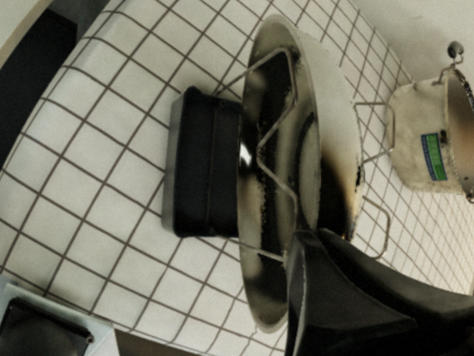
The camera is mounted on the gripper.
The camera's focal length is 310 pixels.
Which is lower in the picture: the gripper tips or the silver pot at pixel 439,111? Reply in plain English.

The gripper tips are lower in the picture.

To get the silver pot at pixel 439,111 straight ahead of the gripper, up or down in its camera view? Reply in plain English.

Going by the hand-eye camera, the hand must shift toward the silver pot at pixel 439,111 up.

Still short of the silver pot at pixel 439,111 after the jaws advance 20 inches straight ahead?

nope

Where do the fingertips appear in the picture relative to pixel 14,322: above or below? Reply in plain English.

The fingertips appear above pixel 14,322 in the picture.

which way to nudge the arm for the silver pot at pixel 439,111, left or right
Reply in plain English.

To line up with the silver pot at pixel 439,111, the gripper must shift right.

